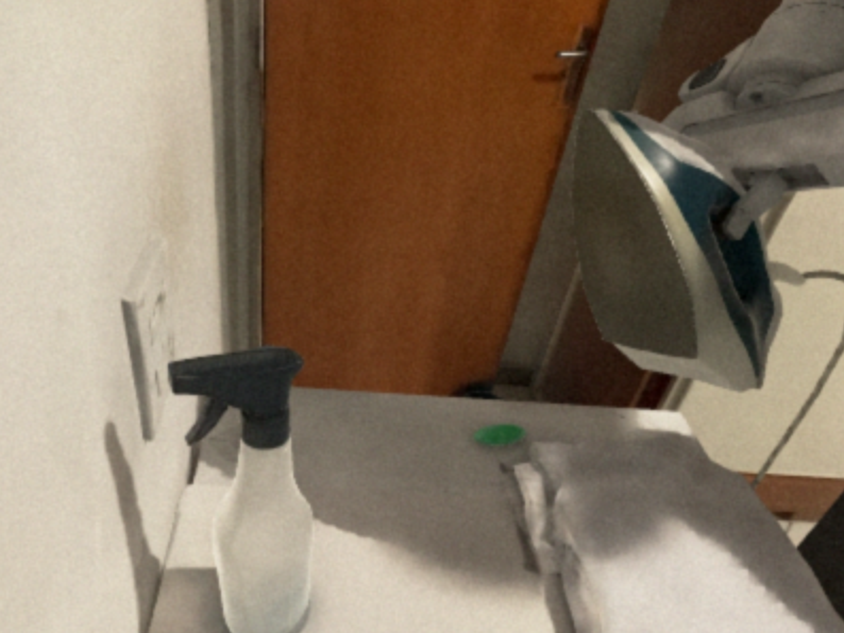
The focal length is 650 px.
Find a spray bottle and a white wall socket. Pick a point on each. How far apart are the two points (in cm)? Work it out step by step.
Spray bottle: pixel (258, 591), depth ≈ 44.7 cm
White wall socket: pixel (152, 309), depth ≈ 41.7 cm
Offset across the image ≈ 20.0 cm
Depth offset = 44.7 - 41.7 = 3.0 cm
Distance = sqrt(offset across the image^2 + depth offset^2) = sqrt(20.0^2 + 3.0^2) = 20.2 cm
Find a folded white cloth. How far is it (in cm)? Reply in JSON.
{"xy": [666, 534], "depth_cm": 56.6}
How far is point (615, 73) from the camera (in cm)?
164.6
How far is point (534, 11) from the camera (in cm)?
134.0
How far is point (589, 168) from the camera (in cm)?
46.5
